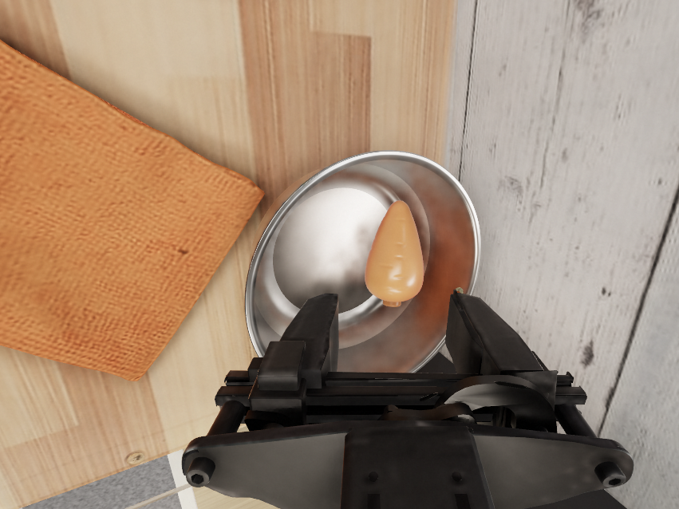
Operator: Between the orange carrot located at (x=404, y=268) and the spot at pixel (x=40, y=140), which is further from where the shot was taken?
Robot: the orange carrot located at (x=404, y=268)
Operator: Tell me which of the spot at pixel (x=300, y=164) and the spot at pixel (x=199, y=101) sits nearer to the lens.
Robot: the spot at pixel (x=199, y=101)
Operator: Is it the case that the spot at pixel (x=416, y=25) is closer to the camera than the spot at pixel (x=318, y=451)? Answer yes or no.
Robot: no
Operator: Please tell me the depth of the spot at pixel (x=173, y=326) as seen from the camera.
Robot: 17.1 centimeters
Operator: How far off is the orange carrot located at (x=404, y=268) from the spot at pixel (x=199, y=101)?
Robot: 11.8 centimeters
